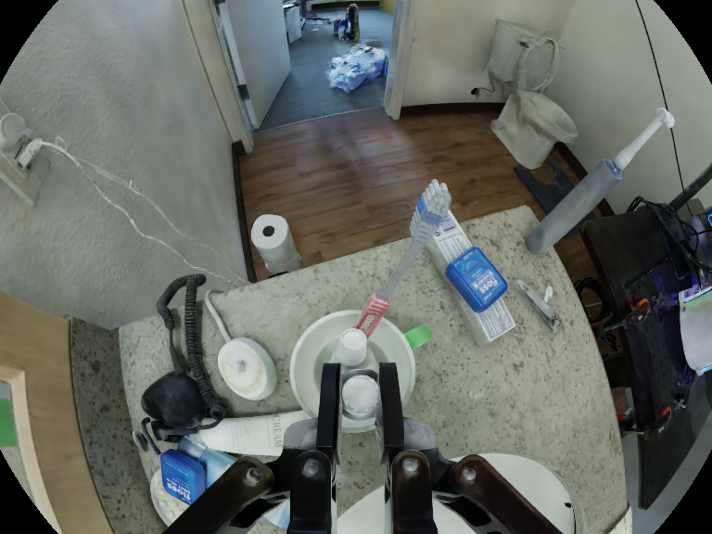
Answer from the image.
The z-distance from the camera to the white toothbrush charger at (x=245, y=354) is 8 in.
Relative to the camera, the electric toothbrush at (x=600, y=189) sits at a depth of 7 in.
The manual toothbrush at (x=428, y=217) sits 5 in from the camera.
The real-world distance between the black charger at (x=185, y=404) and the electric toothbrush at (x=600, y=189) is approximately 16 in.
The camera's distance to the black charger at (x=185, y=404) comes out to 7 in.
The camera is separated from the spot at (x=510, y=247) by 11 in.
Of the spot at (x=451, y=275) and the spot at (x=603, y=300), the one with the larger depth is the spot at (x=603, y=300).
